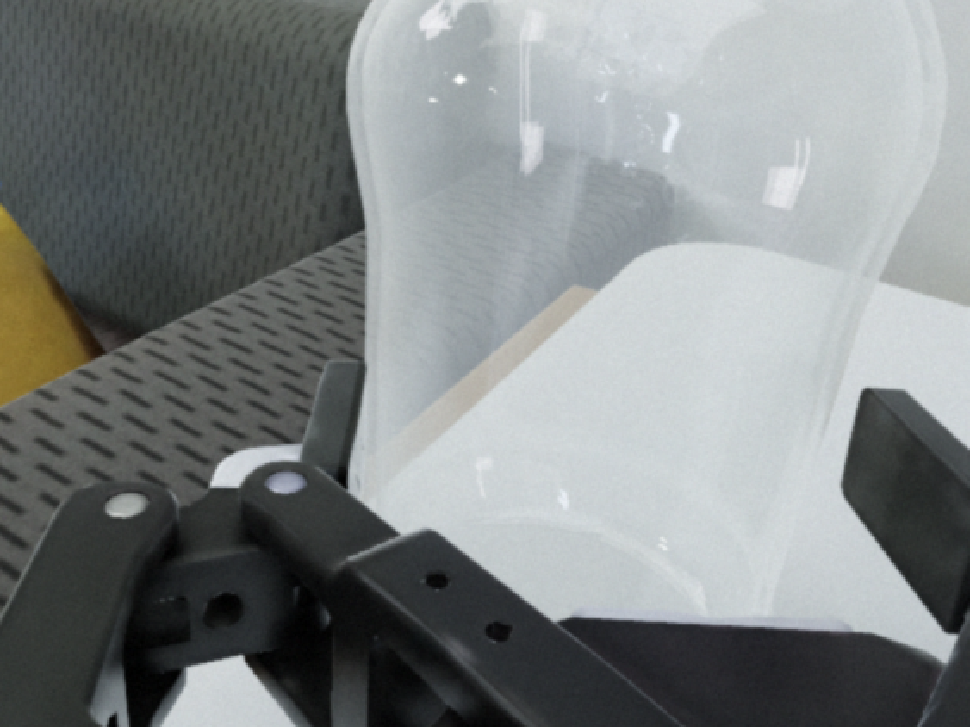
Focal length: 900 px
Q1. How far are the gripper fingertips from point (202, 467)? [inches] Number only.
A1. 7.7

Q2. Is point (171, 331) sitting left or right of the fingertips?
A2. left

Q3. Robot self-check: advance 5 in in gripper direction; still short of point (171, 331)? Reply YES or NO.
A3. YES

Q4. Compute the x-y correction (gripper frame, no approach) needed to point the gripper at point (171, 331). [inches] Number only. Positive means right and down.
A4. -5.9, 3.1

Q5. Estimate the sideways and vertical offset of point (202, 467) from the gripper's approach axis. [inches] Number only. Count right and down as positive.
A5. -4.5, 3.8

